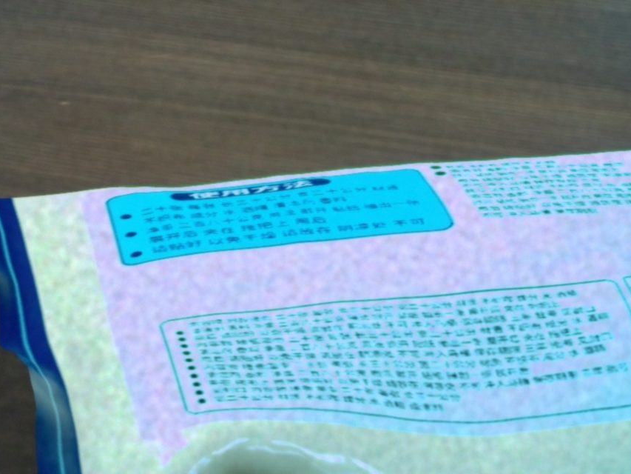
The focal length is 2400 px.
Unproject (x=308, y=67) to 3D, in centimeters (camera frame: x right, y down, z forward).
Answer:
(-0.2, -4.4, 63.0)

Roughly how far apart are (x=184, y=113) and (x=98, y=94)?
2.7 cm

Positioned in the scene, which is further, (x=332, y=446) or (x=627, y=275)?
(x=627, y=275)

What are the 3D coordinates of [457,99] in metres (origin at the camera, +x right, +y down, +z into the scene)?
(0.036, -0.035, 0.609)

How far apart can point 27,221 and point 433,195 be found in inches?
3.33

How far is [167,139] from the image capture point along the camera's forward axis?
0.593 m

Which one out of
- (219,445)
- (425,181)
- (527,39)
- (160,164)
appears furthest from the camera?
(527,39)

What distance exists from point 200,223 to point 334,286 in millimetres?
38

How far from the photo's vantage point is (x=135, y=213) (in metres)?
0.483

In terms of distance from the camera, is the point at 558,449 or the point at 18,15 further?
the point at 18,15

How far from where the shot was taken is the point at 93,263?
46.9 cm

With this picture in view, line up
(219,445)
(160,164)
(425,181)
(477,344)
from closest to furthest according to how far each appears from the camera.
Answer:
(219,445) → (477,344) → (425,181) → (160,164)

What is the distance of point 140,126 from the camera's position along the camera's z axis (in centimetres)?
60.1

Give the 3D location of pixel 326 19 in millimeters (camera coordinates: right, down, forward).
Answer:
(3, -60, 660)

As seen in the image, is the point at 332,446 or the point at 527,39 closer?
the point at 332,446

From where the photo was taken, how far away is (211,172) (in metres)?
0.575

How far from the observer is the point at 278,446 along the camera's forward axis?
0.409 meters

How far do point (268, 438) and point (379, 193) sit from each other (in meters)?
0.091

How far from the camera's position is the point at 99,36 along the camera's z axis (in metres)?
0.655

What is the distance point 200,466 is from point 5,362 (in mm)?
103

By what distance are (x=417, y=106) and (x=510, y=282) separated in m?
0.159

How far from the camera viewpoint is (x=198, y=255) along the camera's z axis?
0.463 metres

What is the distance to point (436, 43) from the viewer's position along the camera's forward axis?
0.642 m
